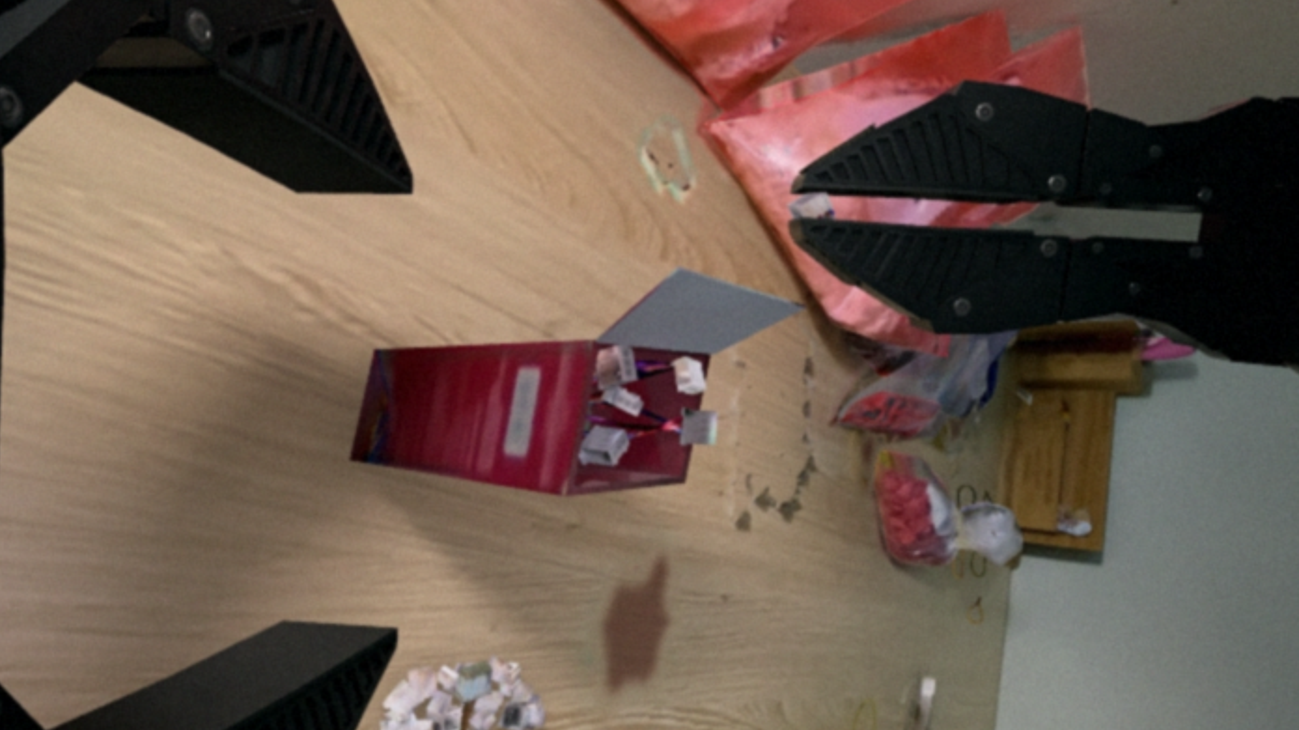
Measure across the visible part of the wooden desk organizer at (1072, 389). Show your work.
Physical size ≈ 9.9 cm
Opposite edges: (1002, 421), (1114, 435)
Size in the image = √((1114 - 1002)² + (435 - 421)²) = 113 px
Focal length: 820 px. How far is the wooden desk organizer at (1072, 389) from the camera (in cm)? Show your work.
Distance from the camera = focal length × physical size / size in the image = 820 × 9.9 / 113 = 71.8 cm
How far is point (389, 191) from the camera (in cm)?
18.0
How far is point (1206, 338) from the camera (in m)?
0.233
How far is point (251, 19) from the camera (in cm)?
12.5
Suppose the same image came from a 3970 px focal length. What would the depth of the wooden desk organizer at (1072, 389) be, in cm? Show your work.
Distance from the camera = focal length × physical size / size in the image = 3970 × 9.9 / 113 = 347.8 cm
